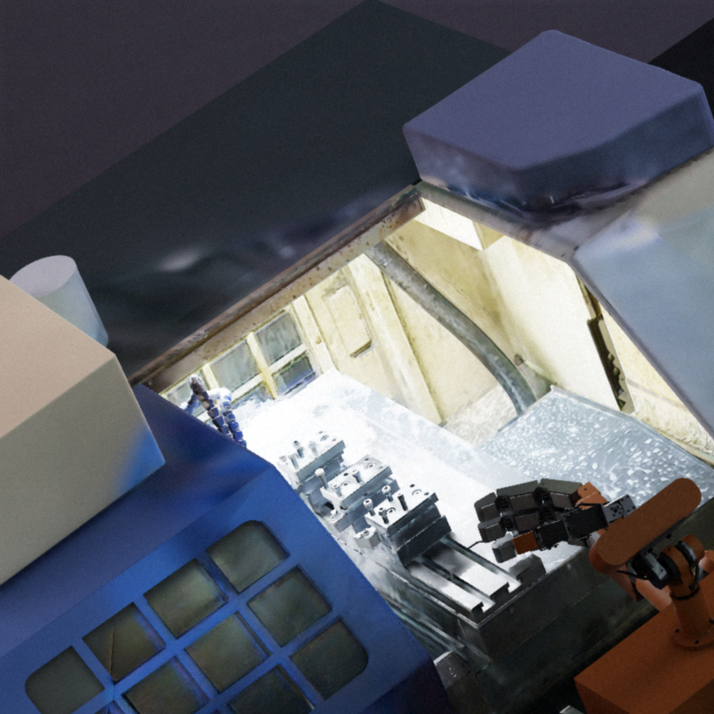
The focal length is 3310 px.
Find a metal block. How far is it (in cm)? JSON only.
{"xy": [414, 533], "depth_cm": 489.5}
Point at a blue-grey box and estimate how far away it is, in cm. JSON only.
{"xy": [589, 104], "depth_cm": 475.4}
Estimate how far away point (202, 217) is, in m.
5.062
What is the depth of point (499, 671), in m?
4.914
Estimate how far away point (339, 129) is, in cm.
514.4
